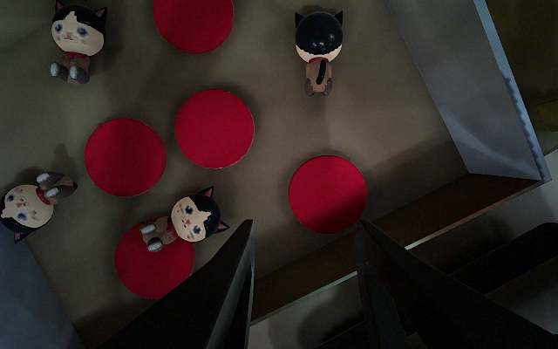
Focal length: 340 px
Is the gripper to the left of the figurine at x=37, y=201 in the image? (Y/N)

N

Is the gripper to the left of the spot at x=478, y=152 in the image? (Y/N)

Y

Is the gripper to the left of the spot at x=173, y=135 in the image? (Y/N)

N

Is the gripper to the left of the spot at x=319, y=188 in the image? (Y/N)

Y

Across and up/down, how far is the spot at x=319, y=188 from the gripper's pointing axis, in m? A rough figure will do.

right by 0.01 m and down by 0.03 m

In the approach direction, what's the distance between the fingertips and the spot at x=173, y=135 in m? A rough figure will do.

about 0.09 m

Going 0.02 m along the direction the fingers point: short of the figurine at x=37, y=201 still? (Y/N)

Y

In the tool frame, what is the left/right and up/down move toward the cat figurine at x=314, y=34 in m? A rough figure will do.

right by 0.01 m and up by 0.05 m

